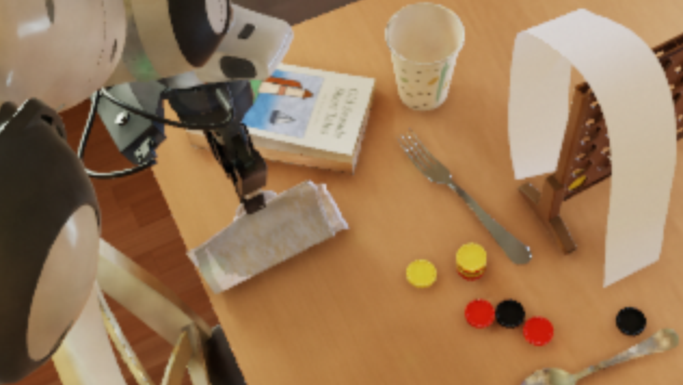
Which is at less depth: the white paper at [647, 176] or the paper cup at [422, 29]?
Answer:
The white paper.
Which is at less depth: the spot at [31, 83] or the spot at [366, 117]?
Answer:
The spot at [31, 83].
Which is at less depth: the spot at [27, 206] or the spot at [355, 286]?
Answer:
The spot at [27, 206].
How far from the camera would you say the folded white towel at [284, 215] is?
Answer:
Roughly 1.069m.
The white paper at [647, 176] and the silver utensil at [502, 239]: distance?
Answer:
Roughly 0.200m.
